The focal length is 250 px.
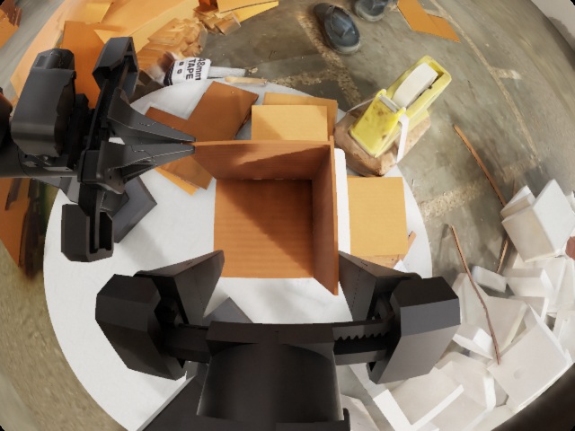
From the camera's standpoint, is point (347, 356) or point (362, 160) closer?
point (347, 356)

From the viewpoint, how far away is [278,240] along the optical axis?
0.955 feet

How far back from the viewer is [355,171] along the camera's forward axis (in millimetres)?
533

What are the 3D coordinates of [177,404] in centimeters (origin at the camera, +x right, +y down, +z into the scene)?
(-13.2, 22.6, 21.1)

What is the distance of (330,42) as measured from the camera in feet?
1.99

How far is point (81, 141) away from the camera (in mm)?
140

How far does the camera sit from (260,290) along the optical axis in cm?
48.3

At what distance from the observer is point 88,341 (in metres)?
0.43

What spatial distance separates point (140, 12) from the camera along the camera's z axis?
14.02 inches

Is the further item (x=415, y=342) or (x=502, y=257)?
(x=502, y=257)

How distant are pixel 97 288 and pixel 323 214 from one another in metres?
0.58

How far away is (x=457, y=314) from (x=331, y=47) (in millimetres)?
770

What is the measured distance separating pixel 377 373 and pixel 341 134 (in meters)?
0.44

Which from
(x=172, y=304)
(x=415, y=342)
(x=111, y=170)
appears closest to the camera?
(x=415, y=342)

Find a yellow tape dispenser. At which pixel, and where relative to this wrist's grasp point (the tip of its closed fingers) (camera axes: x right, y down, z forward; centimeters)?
(384, 135), offset (17.1, -16.7, 19.3)

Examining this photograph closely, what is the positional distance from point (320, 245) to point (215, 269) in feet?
0.36

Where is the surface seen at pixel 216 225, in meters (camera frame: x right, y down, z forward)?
(-0.087, 0.013, 0.291)

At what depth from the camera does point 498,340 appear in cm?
37.1
